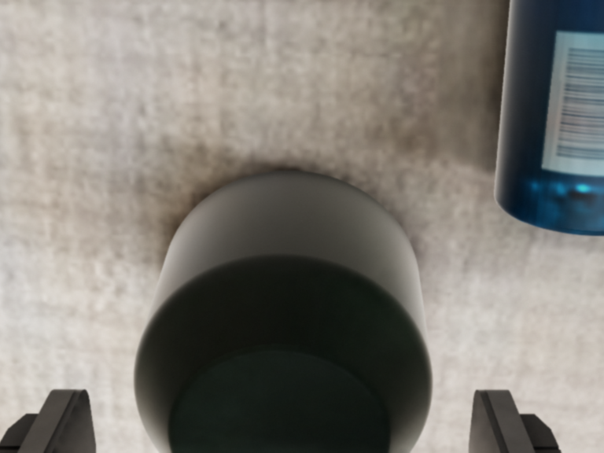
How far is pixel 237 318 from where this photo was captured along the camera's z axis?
15.2cm

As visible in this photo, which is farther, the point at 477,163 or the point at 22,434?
the point at 477,163

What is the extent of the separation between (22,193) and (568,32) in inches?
5.85

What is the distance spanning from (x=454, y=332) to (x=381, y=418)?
2.95 inches

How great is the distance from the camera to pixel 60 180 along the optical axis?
8.10 inches

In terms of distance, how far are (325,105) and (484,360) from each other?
0.309 ft

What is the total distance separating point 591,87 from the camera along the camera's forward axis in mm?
152

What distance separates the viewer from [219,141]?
0.20 meters

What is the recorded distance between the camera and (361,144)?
0.20 m

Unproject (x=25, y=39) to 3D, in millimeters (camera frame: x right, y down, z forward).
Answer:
(-71, -48, 190)

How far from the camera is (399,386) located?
0.519ft

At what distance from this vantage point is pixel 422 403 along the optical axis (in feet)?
0.55

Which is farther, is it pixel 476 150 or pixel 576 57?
pixel 476 150

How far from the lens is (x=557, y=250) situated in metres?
0.21

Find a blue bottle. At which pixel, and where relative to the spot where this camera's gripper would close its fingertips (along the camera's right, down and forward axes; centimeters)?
(554, 169), offset (6.1, -5.4, -0.8)

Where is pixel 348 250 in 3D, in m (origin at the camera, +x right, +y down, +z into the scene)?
(0.011, 0.006, 0.168)

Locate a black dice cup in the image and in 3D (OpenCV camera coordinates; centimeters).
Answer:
[303, 358], at (0.0, 2.7, 14.9)

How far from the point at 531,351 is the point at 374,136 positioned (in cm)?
8.5
